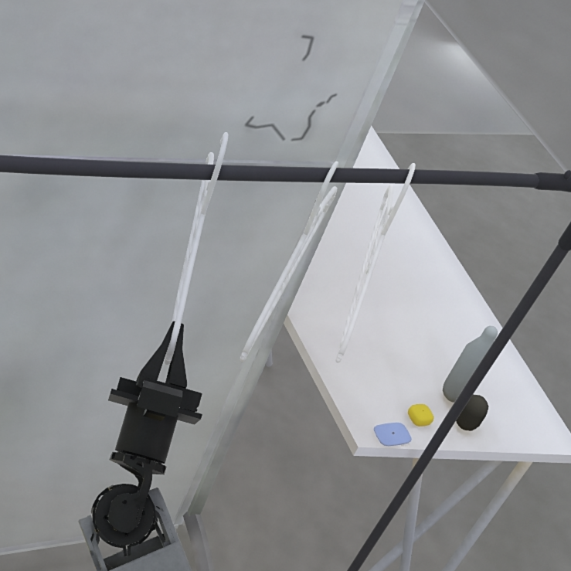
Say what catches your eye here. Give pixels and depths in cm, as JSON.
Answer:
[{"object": "white plastic clothes hanger", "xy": [192, 253], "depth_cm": 128.3}, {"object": "black clothes rack", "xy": [433, 176], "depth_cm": 142.3}]

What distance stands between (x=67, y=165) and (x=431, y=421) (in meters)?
1.04

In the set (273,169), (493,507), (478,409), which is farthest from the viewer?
(493,507)

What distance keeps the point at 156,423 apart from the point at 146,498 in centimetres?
8.1

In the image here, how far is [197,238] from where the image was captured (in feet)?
4.24

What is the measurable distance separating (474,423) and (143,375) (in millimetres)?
984

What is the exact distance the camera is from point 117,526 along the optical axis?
115.2 centimetres

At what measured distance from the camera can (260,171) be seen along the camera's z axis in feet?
4.31

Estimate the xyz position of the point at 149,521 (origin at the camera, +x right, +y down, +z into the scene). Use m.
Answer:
(-0.144, 0.251, 1.167)

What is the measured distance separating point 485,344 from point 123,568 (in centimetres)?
101.9

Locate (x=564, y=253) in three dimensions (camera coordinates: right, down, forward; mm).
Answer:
(411, -48, 1623)

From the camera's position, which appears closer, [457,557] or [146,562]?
[146,562]

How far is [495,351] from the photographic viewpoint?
1.75 metres

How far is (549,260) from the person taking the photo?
1.64 meters

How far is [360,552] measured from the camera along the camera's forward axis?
2.12m

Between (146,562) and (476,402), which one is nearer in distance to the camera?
(146,562)

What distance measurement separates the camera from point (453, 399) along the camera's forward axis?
2085 mm

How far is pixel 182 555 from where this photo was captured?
3.848 ft
